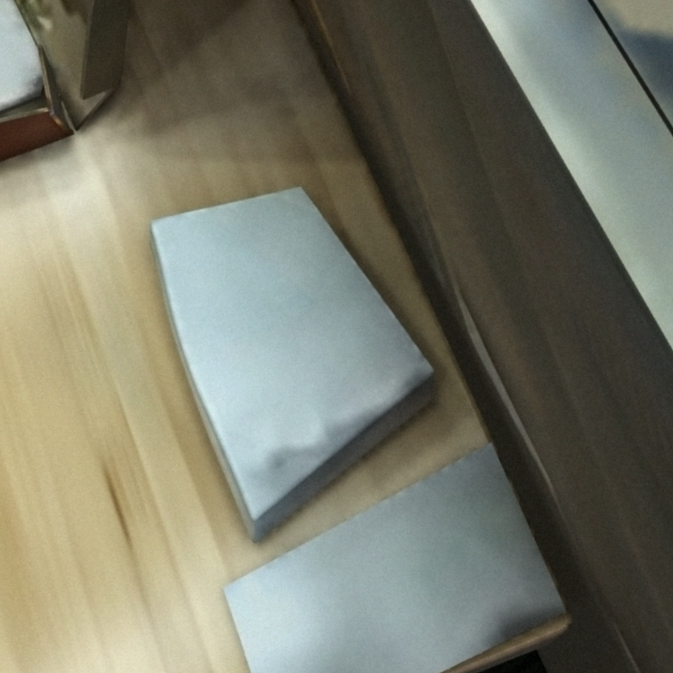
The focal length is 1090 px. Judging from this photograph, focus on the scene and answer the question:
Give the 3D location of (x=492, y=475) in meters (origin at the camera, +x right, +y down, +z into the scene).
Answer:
(0.099, 0.088, 0.685)

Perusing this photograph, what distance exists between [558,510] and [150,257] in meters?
0.321

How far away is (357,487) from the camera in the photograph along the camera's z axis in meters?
0.683

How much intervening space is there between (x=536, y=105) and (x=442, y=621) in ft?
1.244

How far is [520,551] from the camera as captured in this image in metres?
0.665

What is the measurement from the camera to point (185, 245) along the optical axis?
2.333 feet

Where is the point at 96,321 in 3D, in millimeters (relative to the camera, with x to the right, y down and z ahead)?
(-159, -10, 726)

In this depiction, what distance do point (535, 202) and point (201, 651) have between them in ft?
1.193

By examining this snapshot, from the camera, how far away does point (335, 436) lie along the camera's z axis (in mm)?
656

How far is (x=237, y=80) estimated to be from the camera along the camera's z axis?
81.2 centimetres

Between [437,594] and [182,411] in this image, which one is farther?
[182,411]

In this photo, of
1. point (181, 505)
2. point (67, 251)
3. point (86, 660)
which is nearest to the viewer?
point (86, 660)

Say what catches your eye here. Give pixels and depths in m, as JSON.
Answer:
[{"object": "flat grey rectangle", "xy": [320, 626], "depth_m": 0.641}]

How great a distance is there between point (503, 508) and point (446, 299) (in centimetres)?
18.1

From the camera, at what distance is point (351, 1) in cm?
62.7

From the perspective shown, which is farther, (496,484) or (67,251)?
(67,251)

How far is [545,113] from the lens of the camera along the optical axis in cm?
35.4

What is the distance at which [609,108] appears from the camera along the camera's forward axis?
351 millimetres
